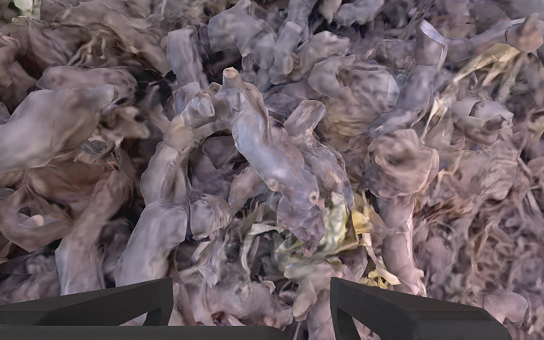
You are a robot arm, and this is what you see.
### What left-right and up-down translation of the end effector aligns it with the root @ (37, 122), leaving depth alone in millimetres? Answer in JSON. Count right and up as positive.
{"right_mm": -141, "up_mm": 74}

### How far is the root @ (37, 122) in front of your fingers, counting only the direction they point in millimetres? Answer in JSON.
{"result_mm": 74}

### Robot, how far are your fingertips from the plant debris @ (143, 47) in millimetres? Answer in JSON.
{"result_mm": 381}

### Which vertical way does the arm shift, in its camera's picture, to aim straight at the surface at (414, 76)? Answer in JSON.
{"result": "up"}

